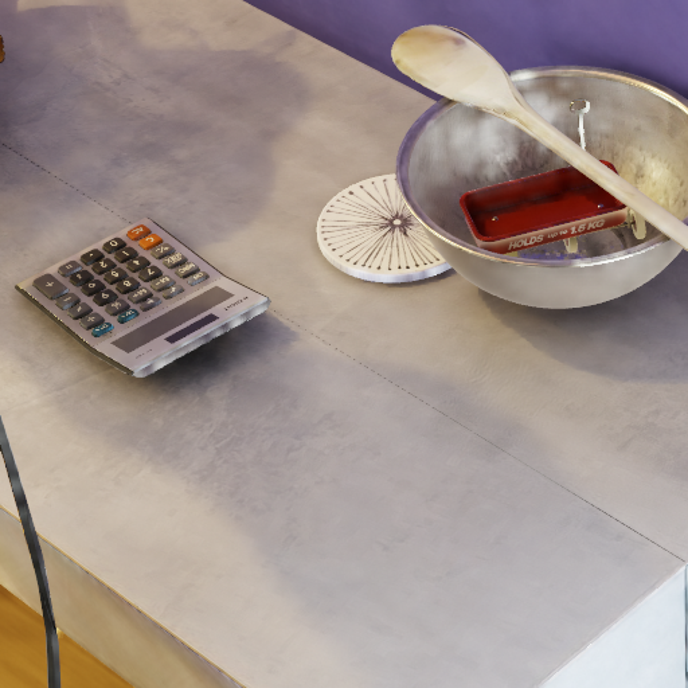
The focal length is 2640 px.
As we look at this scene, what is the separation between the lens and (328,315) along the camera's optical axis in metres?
1.632

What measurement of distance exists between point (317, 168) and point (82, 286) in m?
0.192

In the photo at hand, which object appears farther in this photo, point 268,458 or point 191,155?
point 191,155

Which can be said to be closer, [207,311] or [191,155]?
[207,311]

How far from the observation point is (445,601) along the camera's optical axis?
1.441 meters

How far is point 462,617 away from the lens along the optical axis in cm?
143.1

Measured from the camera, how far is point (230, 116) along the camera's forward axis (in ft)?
5.898

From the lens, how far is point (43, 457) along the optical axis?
155.6cm

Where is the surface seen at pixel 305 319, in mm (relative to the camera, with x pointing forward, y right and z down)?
(1630, -24, -15)

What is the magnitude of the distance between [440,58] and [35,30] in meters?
0.355

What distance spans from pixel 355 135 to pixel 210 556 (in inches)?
15.59

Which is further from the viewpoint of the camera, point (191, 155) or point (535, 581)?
point (191, 155)

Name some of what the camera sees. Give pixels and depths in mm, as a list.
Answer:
- wooden spoon [460, 73]: 1671 mm
- calculator [176, 297]: 1634 mm

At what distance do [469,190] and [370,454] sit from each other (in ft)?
0.736

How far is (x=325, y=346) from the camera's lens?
1.610 metres

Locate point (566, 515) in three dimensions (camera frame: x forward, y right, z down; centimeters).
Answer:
(148.3, 12.5, 9.6)

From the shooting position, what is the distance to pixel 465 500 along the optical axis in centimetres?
149.9

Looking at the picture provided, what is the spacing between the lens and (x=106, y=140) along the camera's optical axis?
1789mm
